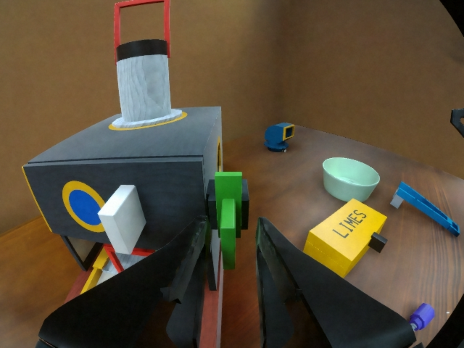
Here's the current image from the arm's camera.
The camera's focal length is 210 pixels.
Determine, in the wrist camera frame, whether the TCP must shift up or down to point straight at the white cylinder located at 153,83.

Up.

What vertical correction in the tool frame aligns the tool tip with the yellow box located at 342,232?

Down by 9.5 cm.

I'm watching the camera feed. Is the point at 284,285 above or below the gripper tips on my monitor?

Below.

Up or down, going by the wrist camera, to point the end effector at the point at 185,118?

Up.

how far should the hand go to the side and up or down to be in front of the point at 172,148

Left by 3.1 cm, up by 3.2 cm.

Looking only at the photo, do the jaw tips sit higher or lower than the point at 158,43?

Lower.

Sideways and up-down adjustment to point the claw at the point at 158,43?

Left by 6.1 cm, up by 10.0 cm.

